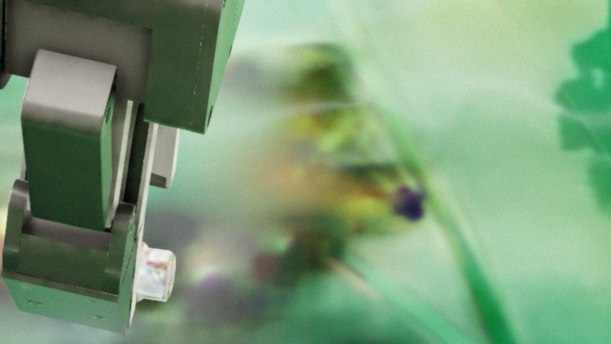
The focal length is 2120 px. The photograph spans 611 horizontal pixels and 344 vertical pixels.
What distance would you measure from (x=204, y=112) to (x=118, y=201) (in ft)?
0.19

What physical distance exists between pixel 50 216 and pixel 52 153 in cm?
3.2

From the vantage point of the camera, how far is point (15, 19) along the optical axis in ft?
1.32

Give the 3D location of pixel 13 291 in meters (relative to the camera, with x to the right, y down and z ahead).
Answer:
(-0.065, 0.027, 0.473)

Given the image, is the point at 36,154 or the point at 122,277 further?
the point at 122,277

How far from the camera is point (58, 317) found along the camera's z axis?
493 mm

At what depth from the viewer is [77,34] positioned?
402mm

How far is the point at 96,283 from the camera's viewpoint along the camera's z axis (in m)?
0.46

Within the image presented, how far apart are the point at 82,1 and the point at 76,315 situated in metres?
0.11

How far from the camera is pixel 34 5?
39.8cm

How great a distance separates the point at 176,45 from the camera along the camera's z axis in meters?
0.40

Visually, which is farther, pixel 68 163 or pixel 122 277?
pixel 122 277

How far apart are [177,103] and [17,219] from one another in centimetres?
5.9

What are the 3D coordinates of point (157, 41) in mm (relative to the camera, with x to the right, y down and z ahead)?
(-28, -24, 396)

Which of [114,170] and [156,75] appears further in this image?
[114,170]

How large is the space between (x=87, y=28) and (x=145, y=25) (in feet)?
0.04

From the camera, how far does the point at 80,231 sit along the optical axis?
459 millimetres

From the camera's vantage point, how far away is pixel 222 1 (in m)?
0.39

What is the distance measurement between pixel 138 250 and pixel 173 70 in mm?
81

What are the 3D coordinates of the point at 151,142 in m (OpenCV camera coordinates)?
(-0.033, -0.006, 0.449)

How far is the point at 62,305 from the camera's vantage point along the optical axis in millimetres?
476
